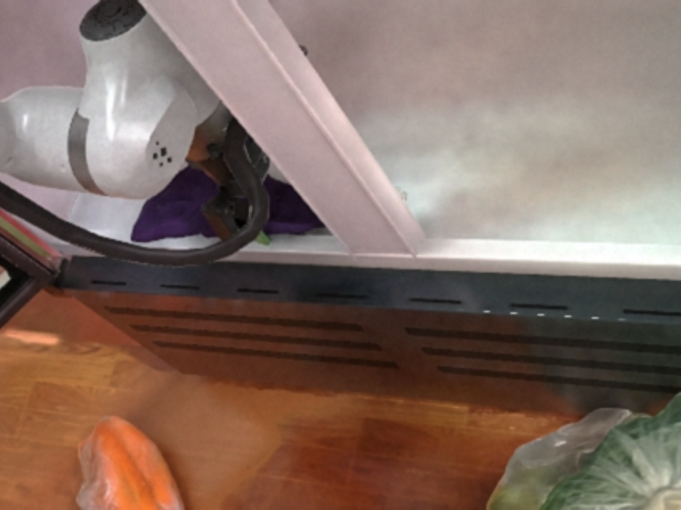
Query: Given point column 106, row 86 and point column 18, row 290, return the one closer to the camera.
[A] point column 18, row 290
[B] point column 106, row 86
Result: B
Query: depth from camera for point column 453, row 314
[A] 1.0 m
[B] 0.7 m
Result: A
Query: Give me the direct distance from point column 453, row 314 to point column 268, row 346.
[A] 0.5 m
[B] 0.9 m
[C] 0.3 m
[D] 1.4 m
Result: C
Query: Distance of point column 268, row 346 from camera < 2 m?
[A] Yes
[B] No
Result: A
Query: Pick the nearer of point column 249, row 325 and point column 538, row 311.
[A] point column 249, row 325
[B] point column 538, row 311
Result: B
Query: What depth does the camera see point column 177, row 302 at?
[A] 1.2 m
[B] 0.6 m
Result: A
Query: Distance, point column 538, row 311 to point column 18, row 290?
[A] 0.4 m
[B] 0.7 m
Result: B
